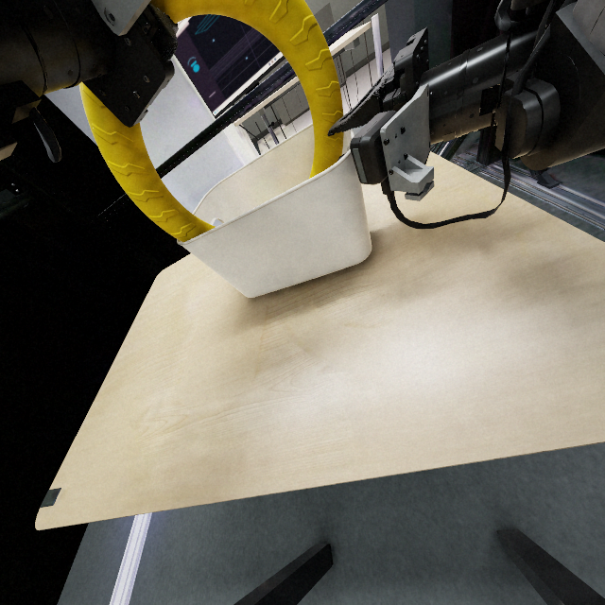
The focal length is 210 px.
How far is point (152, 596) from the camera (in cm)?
71.8
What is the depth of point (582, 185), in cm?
82.7
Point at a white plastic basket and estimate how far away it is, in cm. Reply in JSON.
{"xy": [275, 235], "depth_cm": 25.8}
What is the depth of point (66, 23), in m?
0.107
